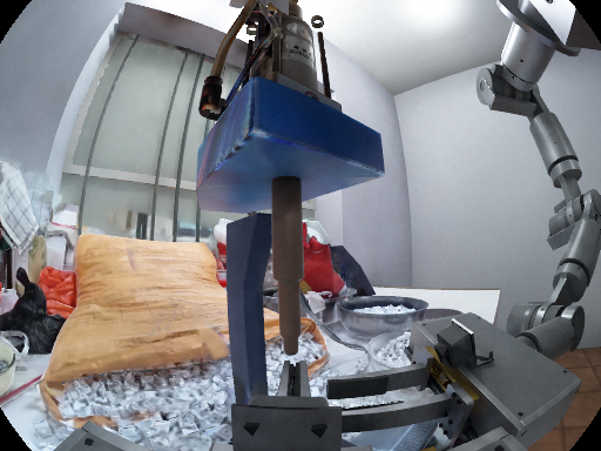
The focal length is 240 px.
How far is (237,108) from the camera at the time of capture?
109 mm

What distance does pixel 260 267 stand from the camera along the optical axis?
215 mm

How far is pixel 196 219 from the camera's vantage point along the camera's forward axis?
1.085 metres

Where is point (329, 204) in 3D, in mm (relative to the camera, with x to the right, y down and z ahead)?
(186, -133, 1555)

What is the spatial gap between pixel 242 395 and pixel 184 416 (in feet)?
0.326

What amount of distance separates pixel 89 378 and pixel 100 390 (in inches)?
1.34

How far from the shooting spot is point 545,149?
1.112 feet

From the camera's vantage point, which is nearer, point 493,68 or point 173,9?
point 493,68

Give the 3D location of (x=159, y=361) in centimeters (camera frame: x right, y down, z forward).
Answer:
(-20.7, 19.9, 27.3)

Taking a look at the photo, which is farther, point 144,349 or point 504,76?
point 504,76

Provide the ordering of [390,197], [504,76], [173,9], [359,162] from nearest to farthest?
[359,162] < [504,76] < [173,9] < [390,197]

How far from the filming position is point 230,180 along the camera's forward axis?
0.501ft

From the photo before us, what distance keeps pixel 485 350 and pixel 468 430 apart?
73 millimetres

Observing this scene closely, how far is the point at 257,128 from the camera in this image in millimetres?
95

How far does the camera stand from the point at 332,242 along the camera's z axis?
150.7cm

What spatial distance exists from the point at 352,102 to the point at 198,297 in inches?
70.20

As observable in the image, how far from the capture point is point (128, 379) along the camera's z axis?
0.736ft
